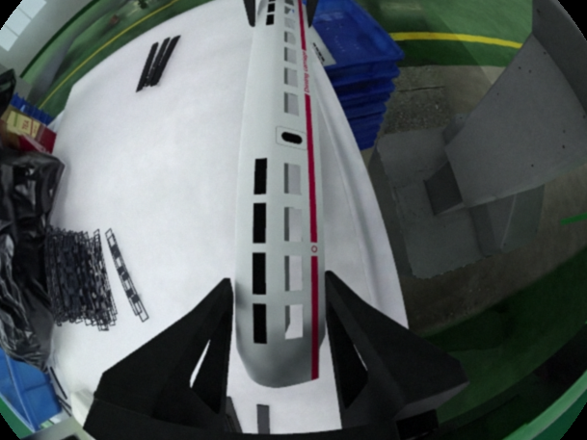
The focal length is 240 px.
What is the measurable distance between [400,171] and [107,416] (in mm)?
820

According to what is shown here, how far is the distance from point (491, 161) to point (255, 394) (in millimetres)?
517

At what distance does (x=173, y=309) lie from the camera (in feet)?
0.512

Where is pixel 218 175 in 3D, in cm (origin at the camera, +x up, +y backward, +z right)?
(3.3, -17.0, -5.6)

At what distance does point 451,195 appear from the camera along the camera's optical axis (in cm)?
55.2

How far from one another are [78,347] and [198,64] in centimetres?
33.5

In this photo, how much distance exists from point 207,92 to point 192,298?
6.95 inches

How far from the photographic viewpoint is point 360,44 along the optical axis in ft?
1.750

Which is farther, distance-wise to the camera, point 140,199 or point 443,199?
point 443,199

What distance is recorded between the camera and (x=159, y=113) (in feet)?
0.632

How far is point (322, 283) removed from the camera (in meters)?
0.110

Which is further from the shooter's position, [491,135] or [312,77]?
[491,135]

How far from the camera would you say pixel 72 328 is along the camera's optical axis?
16.6 centimetres

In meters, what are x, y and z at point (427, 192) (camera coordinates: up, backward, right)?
(0.091, -0.694, 0.437)

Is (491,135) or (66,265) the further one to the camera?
(491,135)

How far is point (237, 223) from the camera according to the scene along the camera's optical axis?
0.363 ft

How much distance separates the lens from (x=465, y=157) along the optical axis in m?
0.430

